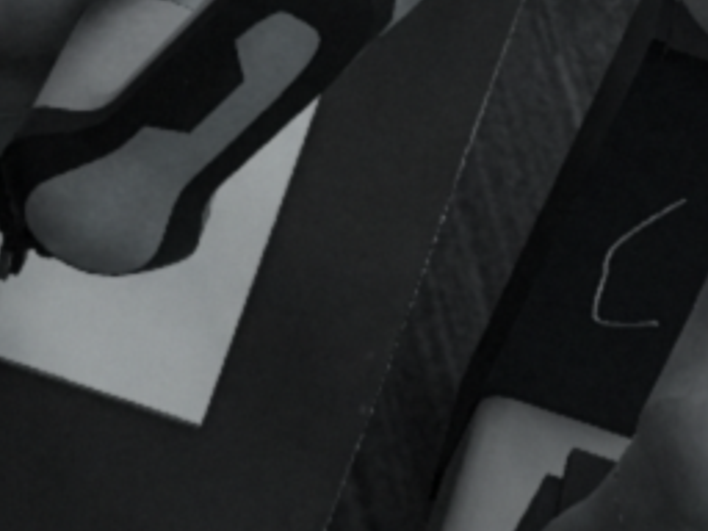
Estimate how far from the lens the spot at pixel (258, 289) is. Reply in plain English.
From the viewpoint of this photo, the spot at pixel (258, 289) is 1.44 m away.
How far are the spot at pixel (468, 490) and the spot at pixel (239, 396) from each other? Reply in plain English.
Between the spot at pixel (468, 490) and the spot at pixel (239, 396), the distance is 0.63 m.
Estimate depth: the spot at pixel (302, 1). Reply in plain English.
From the viewpoint of this photo, the spot at pixel (302, 1) is 0.93 m away.
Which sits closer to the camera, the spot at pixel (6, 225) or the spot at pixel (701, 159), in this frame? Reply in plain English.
In the comparison between the spot at pixel (6, 225) and the spot at pixel (701, 159), the closer to the camera is the spot at pixel (6, 225).
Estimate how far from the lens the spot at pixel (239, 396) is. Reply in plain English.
The spot at pixel (239, 396) appears at a camera distance of 1.39 m.
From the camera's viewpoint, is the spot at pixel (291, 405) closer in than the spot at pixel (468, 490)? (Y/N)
Y
